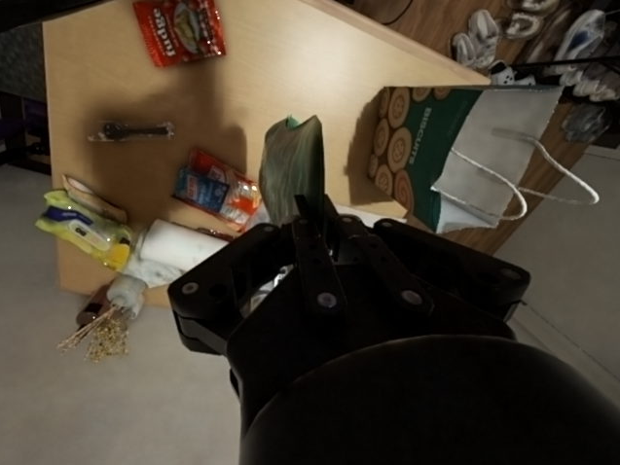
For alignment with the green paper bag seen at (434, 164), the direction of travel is right.
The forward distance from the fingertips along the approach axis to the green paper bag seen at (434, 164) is 20.3 centimeters.
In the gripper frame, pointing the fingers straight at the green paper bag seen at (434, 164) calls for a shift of 22.6 centimeters right and 2.6 centimeters down.
